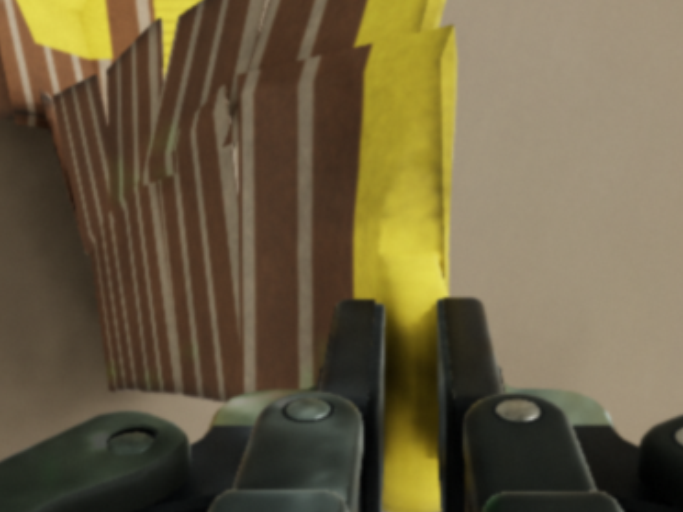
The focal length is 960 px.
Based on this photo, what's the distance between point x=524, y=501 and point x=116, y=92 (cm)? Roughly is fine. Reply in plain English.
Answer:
Around 33 cm.
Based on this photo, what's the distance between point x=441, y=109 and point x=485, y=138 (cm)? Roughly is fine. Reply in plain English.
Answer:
Around 52 cm.
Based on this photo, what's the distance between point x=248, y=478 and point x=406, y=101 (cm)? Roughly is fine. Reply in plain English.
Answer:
Around 10 cm.
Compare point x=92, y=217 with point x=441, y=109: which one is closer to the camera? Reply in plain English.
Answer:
Looks like point x=441, y=109.
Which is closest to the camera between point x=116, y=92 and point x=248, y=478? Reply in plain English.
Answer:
Point x=248, y=478.
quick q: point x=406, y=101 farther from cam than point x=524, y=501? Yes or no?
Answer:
yes
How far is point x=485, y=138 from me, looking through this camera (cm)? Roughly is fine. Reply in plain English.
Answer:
It's roughly 68 cm from the lens.
